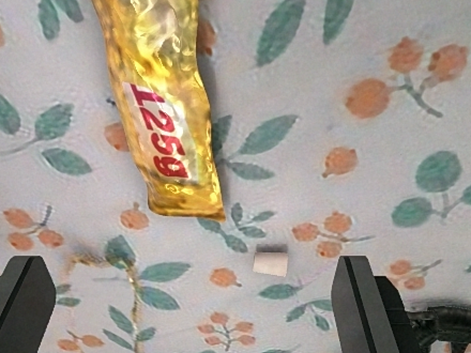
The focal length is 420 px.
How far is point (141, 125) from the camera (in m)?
0.247
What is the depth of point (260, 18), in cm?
23.4
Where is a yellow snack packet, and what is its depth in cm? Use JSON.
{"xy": [169, 144], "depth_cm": 25.1}
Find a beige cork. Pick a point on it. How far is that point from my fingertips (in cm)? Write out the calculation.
Where the fingertips would meet: at (193, 259), depth ≈ 12.9 cm
Beige cork: at (270, 266), depth ≈ 33.7 cm
Ahead = object depth − fingertip depth = 33.7 − 12.9 = 20.8 cm
Right of the fingertips ≈ 4.4 cm
Down from the fingertips ≈ 4.3 cm
Straight-line distance = √(ahead² + right² + down²) = √(20.8² + 4.4² + 4.3²) = 21.7 cm
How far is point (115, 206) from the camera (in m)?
0.326
